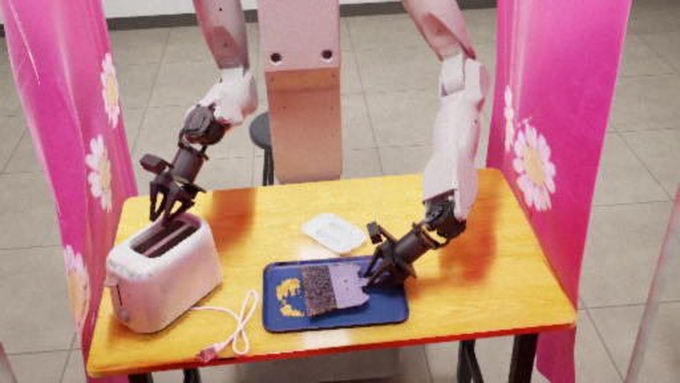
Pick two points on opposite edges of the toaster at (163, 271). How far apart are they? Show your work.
Physical size ≈ 23.9 cm
Edge pixels: (113, 305), (212, 239)
Size in the image = √((212 − 113)² + (305 − 239)²) = 119 px
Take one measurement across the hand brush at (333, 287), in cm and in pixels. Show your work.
Physical size ≈ 13.5 cm
Edge pixels: (304, 292), (366, 283)
Size in the image = √((366 − 304)² + (292 − 283)²) = 63 px
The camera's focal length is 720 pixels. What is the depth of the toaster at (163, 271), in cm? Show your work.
Distance = focal length × physical size / size in the image = 720 × 23.9 / 119 = 144.6 cm
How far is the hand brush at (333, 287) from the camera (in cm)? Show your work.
Distance = focal length × physical size / size in the image = 720 × 13.5 / 63 = 154.3 cm
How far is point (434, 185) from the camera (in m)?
1.528
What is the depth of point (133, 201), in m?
1.885
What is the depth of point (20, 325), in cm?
258.3
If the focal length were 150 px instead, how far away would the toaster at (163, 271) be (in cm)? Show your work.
Distance = focal length × physical size / size in the image = 150 × 23.9 / 119 = 30.1 cm
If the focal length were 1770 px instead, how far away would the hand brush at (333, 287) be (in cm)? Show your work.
Distance = focal length × physical size / size in the image = 1770 × 13.5 / 63 = 379.3 cm
